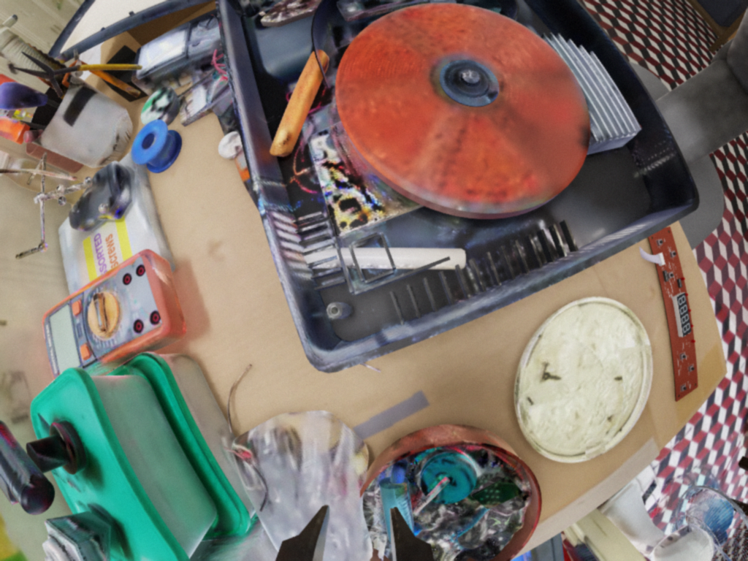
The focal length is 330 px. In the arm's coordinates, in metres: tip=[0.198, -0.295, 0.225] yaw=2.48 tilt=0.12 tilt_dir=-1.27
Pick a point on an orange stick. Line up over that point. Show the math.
Orange stick: at (301, 101)
Going straight down, the gripper lands at: (382, 417)
Offset right in the picture ≈ -0.049 m
Offset up in the picture ≈ 0.234 m
Picture right, in the arm's axes = (cos(yaw), sin(yaw)) = (cos(2.48), sin(2.48)) = (-0.789, 0.614)
Picture up, in the arm's axes = (-sin(yaw), cos(yaw)) = (-0.614, -0.789)
Move = offset right · picture right + offset up · picture up = -0.049 · (-0.789, 0.614) + 0.234 · (-0.614, -0.789) = (-0.105, -0.215) m
Target = tip + move = (0.198, -0.295) + (-0.105, -0.215) = (0.093, -0.510) m
Distance to move = √((-0.105)² + (-0.215)²) = 0.239 m
Lined up to begin with (within 0.02 m)? 0.239 ≥ 0.02, so no
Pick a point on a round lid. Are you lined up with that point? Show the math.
Round lid: at (574, 358)
Going straight down, the gripper lands at: (382, 417)
Offset right in the picture ≈ 0.168 m
Offset up in the picture ≈ 0.045 m
Picture right, in the arm's axes = (cos(yaw), sin(yaw)) = (cos(2.48), sin(2.48)) = (-0.789, 0.614)
Picture up, in the arm's axes = (-sin(yaw), cos(yaw)) = (-0.614, -0.789)
Move = offset right · picture right + offset up · picture up = 0.168 · (-0.789, 0.614) + 0.045 · (-0.614, -0.789) = (-0.160, 0.068) m
Target = tip + move = (0.198, -0.295) + (-0.160, 0.068) = (0.038, -0.227) m
Distance to move = √((-0.160)² + 0.068²) = 0.174 m
Lined up (within 0.02 m)? 0.174 ≥ 0.02, so no
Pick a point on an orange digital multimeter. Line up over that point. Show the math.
Orange digital multimeter: at (74, 332)
Going straight down, the gripper lands at: (382, 417)
Offset right in the picture ≈ -0.276 m
Offset up in the picture ≈ 0.064 m
Picture right, in the arm's axes = (cos(yaw), sin(yaw)) = (cos(2.48), sin(2.48)) = (-0.789, 0.614)
Picture up, in the arm's axes = (-sin(yaw), cos(yaw)) = (-0.614, -0.789)
Move = offset right · picture right + offset up · picture up = -0.276 · (-0.789, 0.614) + 0.064 · (-0.614, -0.789) = (0.178, -0.220) m
Target = tip + move = (0.198, -0.295) + (0.178, -0.220) = (0.376, -0.515) m
Distance to move = √(0.178² + (-0.220)²) = 0.283 m
Lined up to begin with (within 0.02 m)? 0.283 ≥ 0.02, so no
